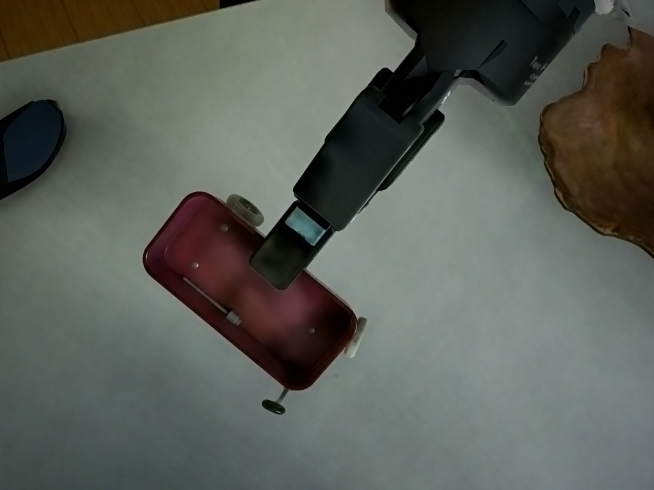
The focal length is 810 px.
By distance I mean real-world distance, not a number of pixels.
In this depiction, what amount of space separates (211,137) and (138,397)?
19.7 cm

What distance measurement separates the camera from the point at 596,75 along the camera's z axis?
57.5 cm

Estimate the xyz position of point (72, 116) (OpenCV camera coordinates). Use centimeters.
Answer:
(-17.8, -9.0, 56.4)

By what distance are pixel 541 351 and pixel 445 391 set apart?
6.8 centimetres

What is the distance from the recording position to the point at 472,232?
540mm

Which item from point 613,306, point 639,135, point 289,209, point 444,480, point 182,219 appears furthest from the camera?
point 639,135

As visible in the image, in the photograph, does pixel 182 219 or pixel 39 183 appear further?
pixel 39 183

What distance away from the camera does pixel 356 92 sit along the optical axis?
0.60 m

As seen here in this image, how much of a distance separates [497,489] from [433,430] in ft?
0.15

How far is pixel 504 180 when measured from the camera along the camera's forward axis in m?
0.57

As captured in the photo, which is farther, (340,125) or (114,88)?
(114,88)

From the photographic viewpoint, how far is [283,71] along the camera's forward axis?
1.991 ft

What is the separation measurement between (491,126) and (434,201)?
0.284ft

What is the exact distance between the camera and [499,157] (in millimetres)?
579

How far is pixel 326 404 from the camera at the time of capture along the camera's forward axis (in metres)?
0.46

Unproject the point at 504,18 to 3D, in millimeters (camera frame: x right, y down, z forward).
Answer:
(70, -90, 321)

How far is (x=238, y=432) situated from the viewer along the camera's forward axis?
0.45 m
